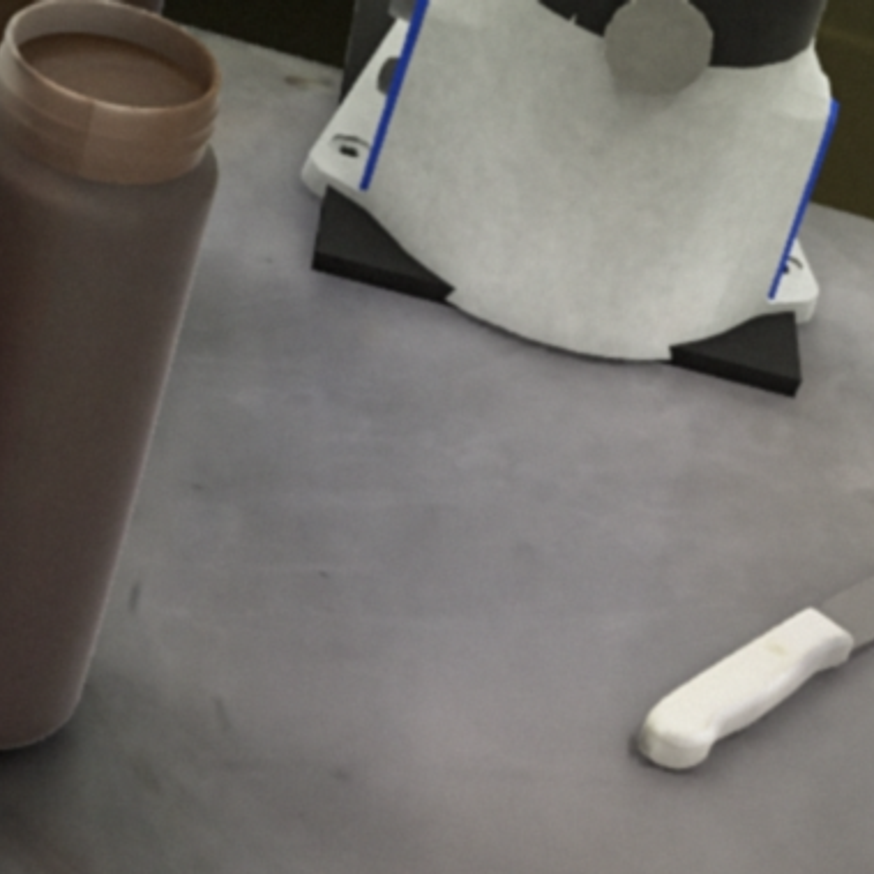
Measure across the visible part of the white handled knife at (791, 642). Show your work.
Physical size ≈ 1.8 cm
Endpoints: (779, 624), (811, 672)
Size in pixels = √((811 − 779)² + (672 − 624)²) = 58 px
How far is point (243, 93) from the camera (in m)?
1.03
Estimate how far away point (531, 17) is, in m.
0.91
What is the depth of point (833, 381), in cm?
97.8
